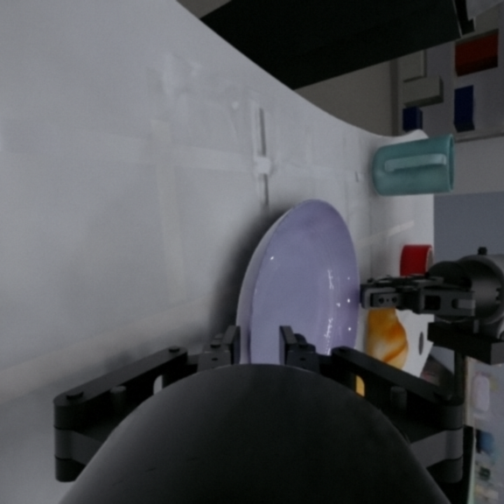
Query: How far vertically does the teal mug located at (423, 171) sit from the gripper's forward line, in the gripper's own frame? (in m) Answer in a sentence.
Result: The up/down move of the end effector in its own frame that lines it up with the teal mug located at (423, 171) is 0.151 meters up.
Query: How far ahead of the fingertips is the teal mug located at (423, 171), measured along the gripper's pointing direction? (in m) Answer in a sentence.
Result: Along the tool axis, the teal mug located at (423, 171) sits beyond the tool tip by 0.240 meters.
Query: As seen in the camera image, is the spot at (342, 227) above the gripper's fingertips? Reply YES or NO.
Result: YES.
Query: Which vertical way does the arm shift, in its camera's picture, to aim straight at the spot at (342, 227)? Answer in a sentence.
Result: In my own camera frame, to point at the spot at (342, 227) I have to go up.
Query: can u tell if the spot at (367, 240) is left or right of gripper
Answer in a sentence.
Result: To center on the spot at (367, 240), the arm must translate right.
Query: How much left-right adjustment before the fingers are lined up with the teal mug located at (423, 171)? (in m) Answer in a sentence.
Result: The lateral shift required before the jaws line up with the teal mug located at (423, 171) is 0.212 meters right.
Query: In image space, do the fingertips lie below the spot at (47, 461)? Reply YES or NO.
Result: NO.
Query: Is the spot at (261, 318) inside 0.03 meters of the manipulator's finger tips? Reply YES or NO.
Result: NO
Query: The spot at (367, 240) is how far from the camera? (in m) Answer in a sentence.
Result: The spot at (367, 240) is at a depth of 0.469 meters.
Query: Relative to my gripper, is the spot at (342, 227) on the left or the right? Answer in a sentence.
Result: For alignment with the spot at (342, 227), the direction of travel is right.
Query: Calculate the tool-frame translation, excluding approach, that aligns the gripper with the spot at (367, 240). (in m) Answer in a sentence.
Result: To center the spot at (367, 240) on the tool axis, the gripper moves 0.154 meters right and 0.061 meters up.
